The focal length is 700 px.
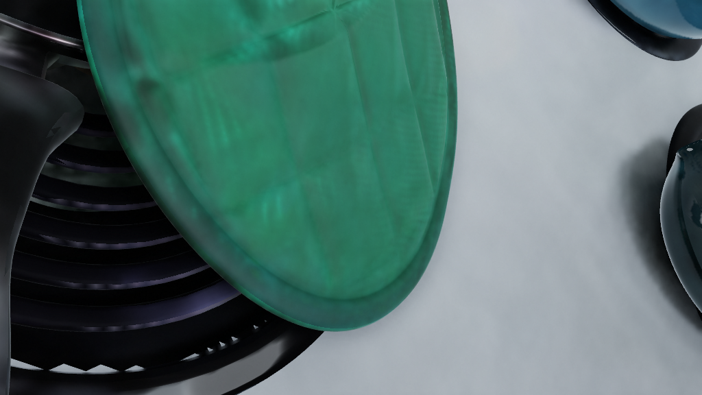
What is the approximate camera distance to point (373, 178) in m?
0.252

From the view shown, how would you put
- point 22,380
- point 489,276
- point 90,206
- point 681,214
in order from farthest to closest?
point 681,214 → point 489,276 → point 90,206 → point 22,380

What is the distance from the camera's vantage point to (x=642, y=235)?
38.7cm

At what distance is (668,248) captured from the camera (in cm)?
37.1

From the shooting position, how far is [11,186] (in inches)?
5.50

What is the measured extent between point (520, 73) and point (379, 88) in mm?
149

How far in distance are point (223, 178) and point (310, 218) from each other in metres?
0.037

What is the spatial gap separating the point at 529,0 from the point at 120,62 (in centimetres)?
29.2

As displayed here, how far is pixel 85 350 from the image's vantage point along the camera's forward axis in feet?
0.691

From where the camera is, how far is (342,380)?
9.68 inches

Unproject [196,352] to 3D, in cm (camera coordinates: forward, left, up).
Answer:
(22.9, 5.1, -5.1)

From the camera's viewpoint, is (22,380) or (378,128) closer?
(22,380)

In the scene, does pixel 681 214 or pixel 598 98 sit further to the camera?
pixel 598 98

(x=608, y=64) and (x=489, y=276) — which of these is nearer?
(x=489, y=276)

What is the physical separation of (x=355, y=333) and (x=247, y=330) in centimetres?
4.2

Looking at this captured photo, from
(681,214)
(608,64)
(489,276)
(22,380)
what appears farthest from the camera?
(608,64)

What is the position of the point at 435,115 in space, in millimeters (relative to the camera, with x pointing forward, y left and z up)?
(293, -35, 34)

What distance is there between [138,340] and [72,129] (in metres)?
0.082

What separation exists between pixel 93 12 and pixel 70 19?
5.5 centimetres

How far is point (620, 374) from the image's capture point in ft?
1.096

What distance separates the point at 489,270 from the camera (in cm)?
30.8

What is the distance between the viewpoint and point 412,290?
268 mm

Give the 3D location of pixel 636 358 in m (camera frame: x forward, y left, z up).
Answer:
(0.345, -0.141, -0.079)
